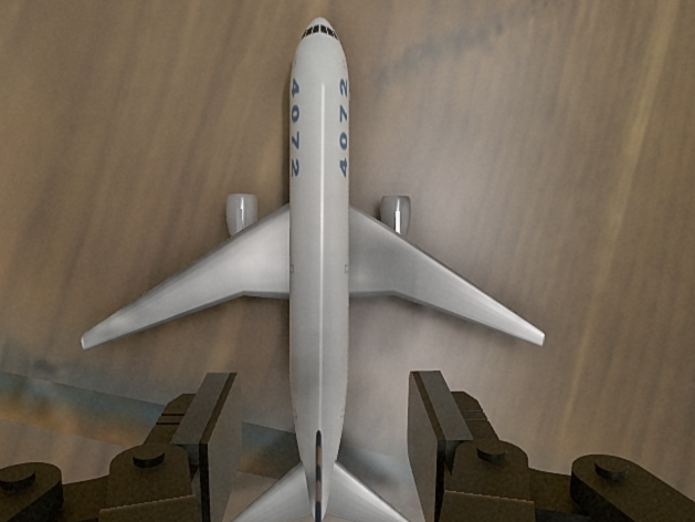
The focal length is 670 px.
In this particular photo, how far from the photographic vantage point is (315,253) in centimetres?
18.0

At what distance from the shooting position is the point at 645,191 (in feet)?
0.679

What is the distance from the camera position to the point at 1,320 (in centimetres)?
20.0

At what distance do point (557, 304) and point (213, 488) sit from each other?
12.6 centimetres

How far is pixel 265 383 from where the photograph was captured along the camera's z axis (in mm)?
204

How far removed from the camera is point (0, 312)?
0.657 ft

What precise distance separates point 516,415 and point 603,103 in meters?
0.101

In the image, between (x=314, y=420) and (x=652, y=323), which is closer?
(x=314, y=420)

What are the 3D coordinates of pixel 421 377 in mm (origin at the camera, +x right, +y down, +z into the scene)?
(16, 26, 147)

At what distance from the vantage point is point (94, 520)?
0.102 metres

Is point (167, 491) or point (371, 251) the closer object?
point (167, 491)

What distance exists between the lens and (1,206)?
0.655 ft

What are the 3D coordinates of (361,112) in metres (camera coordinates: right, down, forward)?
(0.004, -0.045, 0.203)

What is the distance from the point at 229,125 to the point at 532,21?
9.8cm

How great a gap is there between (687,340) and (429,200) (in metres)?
0.094

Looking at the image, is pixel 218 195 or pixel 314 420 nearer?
pixel 314 420

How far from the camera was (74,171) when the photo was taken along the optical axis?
20.0cm
